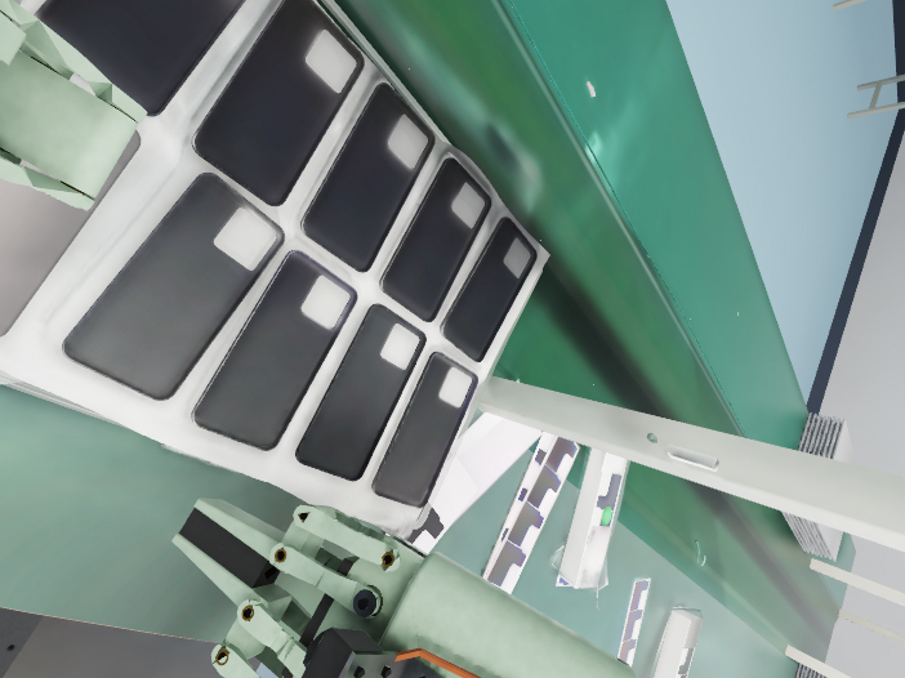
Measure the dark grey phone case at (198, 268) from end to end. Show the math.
Physical size ~ 17.1 cm
Endpoints: (109, 378), (252, 203)
Size in pixels = sqrt((252 - 109)**2 + (378 - 203)**2) = 226 px
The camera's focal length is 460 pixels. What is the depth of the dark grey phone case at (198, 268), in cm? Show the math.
Depth = focal length * physical size / size in pixels = 460 * 17.1 / 226 = 34.8 cm
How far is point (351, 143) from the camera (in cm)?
43.8
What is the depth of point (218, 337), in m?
0.381
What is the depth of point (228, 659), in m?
0.201
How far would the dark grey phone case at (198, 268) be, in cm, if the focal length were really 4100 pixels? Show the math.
Depth = focal length * physical size / size in pixels = 4100 * 17.1 / 226 = 310.2 cm
